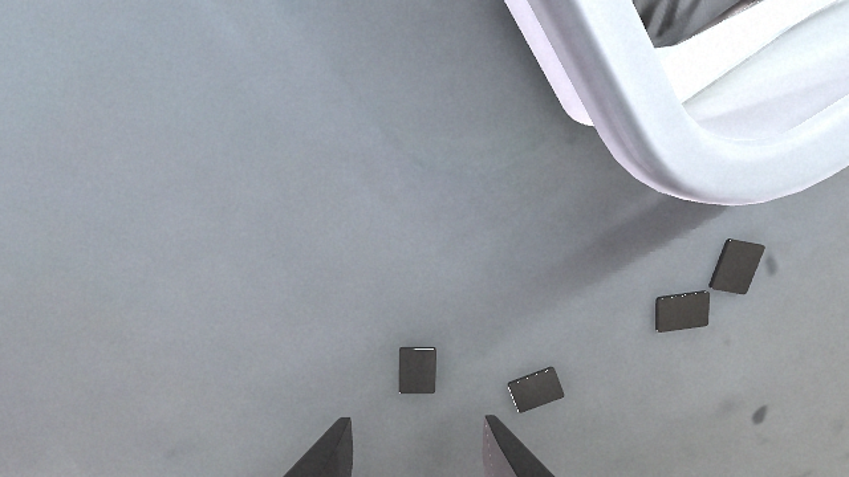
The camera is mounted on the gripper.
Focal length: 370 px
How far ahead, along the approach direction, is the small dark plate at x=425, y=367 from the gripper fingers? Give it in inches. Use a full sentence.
The along-axis distance from the fingertips to the small dark plate at x=425, y=367 works out to 1.3 inches.
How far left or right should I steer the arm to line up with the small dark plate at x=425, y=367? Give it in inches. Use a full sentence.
Centering the tool tip on the small dark plate at x=425, y=367 calls for a sideways translation of 0.1 inches to the right.
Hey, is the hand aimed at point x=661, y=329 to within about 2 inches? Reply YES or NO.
NO.
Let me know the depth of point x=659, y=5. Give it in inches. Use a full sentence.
From where the picture was taken, point x=659, y=5 is about 4.0 inches away.
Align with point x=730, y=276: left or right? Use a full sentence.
Point x=730, y=276 is positioned to the gripper's right.
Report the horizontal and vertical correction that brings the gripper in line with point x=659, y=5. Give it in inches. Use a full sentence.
Before approaching point x=659, y=5, the arm must first move 2.6 inches to the right and 4.4 inches up.
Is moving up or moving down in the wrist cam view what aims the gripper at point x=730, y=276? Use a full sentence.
In my own camera frame, to point at point x=730, y=276 I have to go up.
